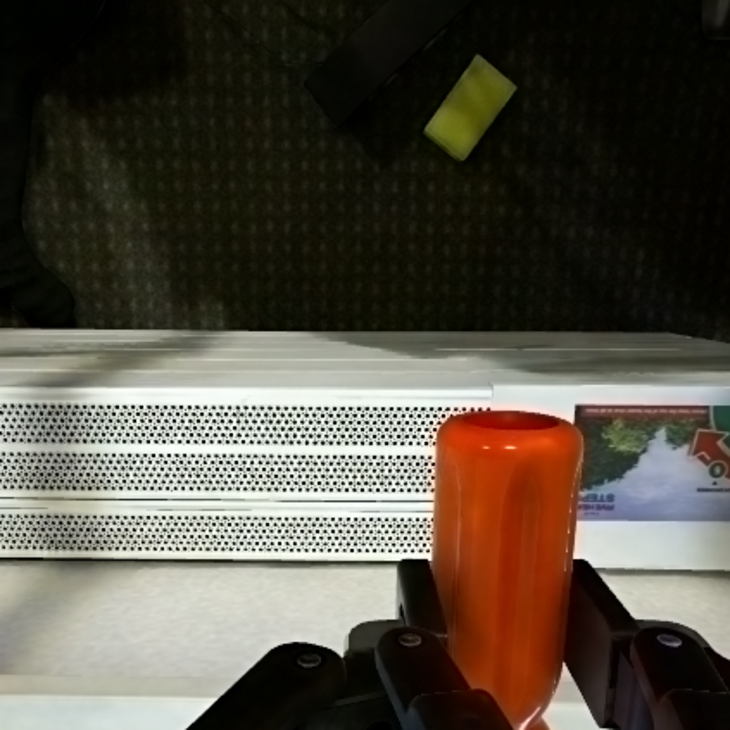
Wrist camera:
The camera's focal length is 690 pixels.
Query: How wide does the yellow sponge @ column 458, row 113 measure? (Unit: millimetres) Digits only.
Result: 67
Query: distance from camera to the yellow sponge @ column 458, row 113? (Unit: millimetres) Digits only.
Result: 926
